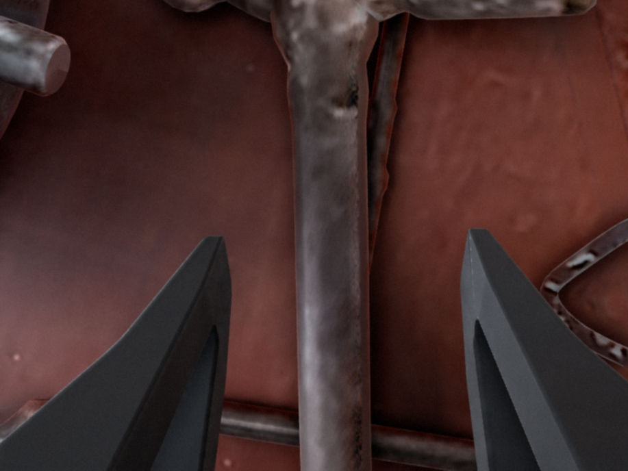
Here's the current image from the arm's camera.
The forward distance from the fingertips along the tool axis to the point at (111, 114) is 59 mm.
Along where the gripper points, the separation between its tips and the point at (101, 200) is 46 mm.
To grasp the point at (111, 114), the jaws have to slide left.
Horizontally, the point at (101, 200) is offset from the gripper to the left.
